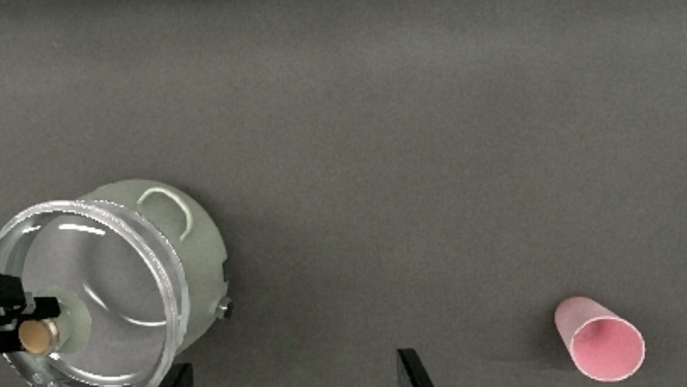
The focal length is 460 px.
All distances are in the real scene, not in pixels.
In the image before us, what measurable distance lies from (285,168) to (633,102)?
445 millimetres

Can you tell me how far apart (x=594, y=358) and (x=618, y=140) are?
26.8 centimetres

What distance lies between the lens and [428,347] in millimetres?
662

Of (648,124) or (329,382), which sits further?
(329,382)

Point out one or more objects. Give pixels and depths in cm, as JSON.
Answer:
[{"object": "pink cup", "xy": [596, 342], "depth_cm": 61.7}]

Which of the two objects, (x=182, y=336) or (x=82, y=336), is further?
(x=182, y=336)

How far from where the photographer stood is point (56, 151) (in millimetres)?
670

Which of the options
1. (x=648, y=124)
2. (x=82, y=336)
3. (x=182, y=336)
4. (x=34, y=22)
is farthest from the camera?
(x=34, y=22)

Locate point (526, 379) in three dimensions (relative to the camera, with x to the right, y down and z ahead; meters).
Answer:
(0.243, 0.247, 0.656)

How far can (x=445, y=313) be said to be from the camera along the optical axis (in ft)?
2.138

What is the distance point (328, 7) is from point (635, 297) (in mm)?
543

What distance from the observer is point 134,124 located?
0.651 meters

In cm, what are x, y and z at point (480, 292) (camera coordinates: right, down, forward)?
(18.1, 13.1, 64.2)

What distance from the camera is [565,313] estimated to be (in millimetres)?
599

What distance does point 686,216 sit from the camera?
599 mm

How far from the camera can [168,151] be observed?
25.69 inches

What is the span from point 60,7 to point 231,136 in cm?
31.7

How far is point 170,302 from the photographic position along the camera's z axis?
46.8 cm
